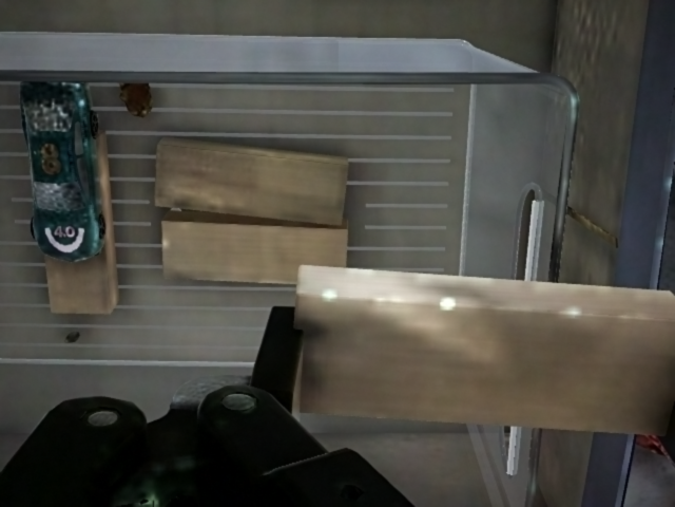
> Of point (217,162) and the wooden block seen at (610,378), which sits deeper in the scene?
point (217,162)
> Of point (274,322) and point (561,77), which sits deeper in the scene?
point (561,77)
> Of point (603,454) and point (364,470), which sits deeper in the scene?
point (603,454)
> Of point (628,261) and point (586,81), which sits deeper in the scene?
point (586,81)
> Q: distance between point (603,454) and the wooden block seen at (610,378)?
Close to 4.8 inches.
